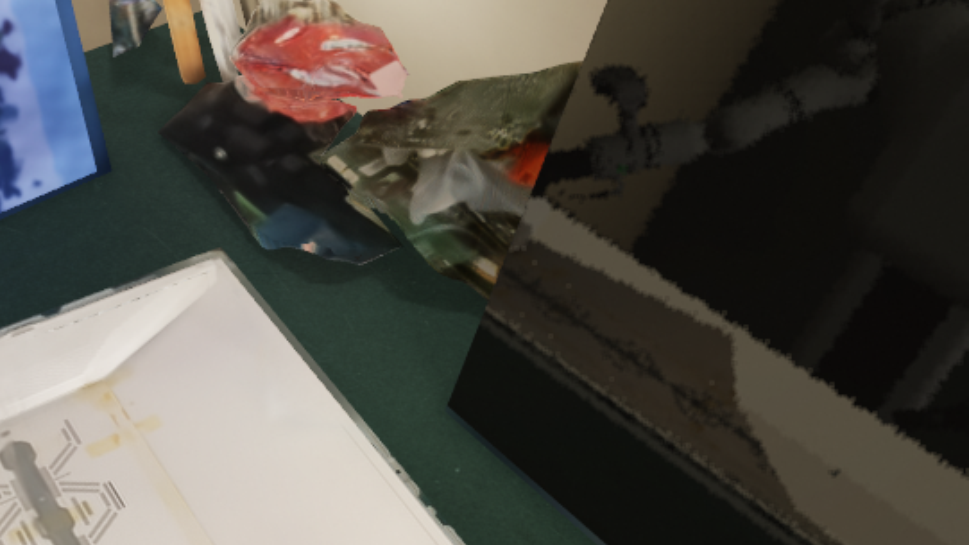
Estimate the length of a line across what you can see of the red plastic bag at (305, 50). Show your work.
True size ~ 14.7 cm
Opposite edges: (233, 50), (394, 50)
Apparent size = 394 - 233 = 161 px
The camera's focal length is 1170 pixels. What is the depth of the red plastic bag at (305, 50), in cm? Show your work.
Depth = focal length * true size / apparent size = 1170 * 14.7 / 161 = 106.8 cm
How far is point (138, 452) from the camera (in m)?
0.828
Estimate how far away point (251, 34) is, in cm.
105.0
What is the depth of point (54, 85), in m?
1.017
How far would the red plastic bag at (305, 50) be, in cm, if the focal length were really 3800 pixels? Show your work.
Depth = focal length * true size / apparent size = 3800 * 14.7 / 161 = 347.0 cm
